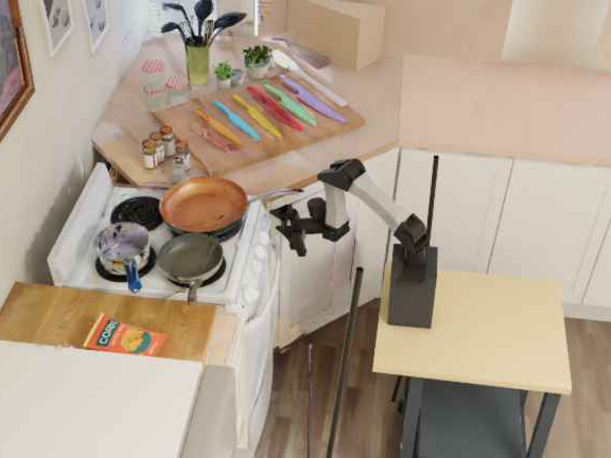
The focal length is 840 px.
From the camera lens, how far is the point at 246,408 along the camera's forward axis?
2884mm

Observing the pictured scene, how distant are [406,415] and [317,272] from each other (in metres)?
0.86

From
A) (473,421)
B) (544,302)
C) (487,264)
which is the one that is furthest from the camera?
(487,264)

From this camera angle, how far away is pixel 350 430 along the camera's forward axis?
10.848ft

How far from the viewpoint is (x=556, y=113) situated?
3.45 meters

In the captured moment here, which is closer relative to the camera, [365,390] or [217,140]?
[217,140]

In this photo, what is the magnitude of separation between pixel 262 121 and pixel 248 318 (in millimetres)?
891

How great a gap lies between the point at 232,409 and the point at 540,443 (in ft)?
5.05

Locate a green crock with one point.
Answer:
(198, 42)

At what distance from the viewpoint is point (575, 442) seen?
329.6 cm

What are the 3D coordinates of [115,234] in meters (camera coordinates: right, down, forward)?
(-0.609, 0.019, 2.719)

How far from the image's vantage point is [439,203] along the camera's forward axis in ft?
11.36

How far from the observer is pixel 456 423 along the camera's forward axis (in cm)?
301.2

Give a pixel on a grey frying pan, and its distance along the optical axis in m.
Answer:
(182, 261), 2.683 m

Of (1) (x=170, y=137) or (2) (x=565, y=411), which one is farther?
(2) (x=565, y=411)

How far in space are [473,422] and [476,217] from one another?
2.906 feet

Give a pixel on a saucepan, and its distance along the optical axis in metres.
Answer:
(124,254), 2.708 metres

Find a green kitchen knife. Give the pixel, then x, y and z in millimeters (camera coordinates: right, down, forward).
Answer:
(302, 115), at (-10, -447, 3309)

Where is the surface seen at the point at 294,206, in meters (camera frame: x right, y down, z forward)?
(-0.041, -0.083, 3.092)

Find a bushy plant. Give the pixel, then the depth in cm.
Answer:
[255, 62], 355.1 cm

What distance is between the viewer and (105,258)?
101.92 inches

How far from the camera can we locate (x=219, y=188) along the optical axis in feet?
9.64
